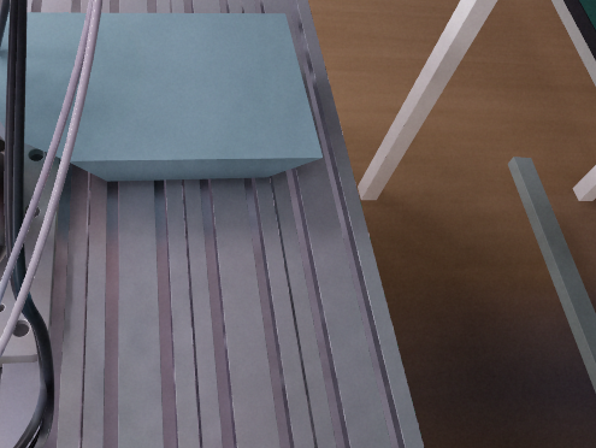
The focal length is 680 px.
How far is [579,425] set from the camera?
152.0cm

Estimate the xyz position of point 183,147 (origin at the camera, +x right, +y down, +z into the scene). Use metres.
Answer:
(-0.094, -0.062, 0.544)

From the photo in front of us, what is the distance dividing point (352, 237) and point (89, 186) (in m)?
0.234

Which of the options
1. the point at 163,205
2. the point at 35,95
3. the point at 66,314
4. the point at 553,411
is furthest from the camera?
the point at 553,411

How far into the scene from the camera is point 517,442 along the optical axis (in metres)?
1.463

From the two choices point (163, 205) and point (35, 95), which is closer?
point (35, 95)

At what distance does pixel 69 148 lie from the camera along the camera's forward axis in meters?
0.240

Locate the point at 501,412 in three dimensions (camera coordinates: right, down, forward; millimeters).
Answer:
(396, 367, 1488)

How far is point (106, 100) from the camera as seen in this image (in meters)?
0.549

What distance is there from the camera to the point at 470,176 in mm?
1814

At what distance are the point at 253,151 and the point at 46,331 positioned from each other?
254 millimetres

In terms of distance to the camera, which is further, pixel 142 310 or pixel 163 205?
pixel 163 205

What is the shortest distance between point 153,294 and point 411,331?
42.30 inches

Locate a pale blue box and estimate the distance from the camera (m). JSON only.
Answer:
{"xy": [137, 108], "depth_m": 0.553}

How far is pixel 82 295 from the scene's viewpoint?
510 millimetres

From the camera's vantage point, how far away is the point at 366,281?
583 millimetres

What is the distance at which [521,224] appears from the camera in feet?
5.805

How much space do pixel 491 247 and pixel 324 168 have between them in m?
1.158
